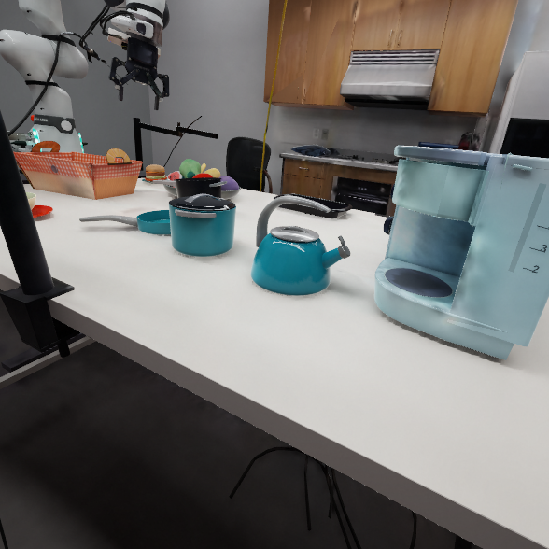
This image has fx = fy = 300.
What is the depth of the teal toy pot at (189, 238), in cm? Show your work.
Real size ≈ 10.4 cm
Edges: (171, 230), (234, 232)
Size in pixels = √((234 - 171)² + (232 - 230)²) = 63 px
Distance from the camera = focal length × real size / size in pixels = 300 × 10.4 / 63 = 49.5 cm
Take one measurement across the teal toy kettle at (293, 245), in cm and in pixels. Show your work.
Real size ≈ 14.7 cm
Edges: (255, 240), (350, 253)
Size in pixels = √((350 - 255)² + (253 - 240)²) = 96 px
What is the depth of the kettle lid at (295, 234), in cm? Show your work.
Real size ≈ 7.2 cm
Edges: (270, 234), (318, 234)
Size in pixels = 318 - 270 = 48 px
Distance from the camera = focal length × real size / size in pixels = 300 × 7.2 / 48 = 45.0 cm
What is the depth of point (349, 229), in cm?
81.1
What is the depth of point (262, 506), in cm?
83.9
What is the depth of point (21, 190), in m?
0.312
